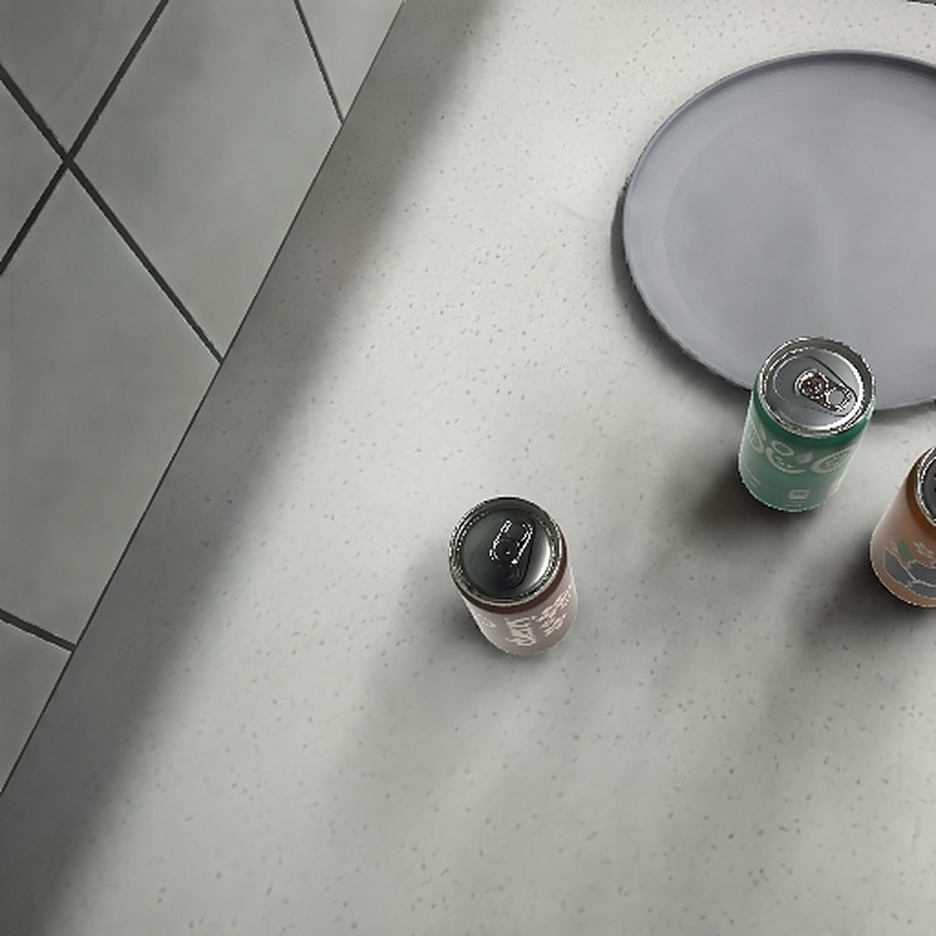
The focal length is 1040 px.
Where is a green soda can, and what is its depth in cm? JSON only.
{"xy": [807, 379], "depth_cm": 50.2}
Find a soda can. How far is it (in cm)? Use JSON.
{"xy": [510, 542], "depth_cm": 49.4}
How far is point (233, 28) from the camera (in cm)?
58.9
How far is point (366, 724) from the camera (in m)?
0.57
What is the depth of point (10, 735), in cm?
58.0
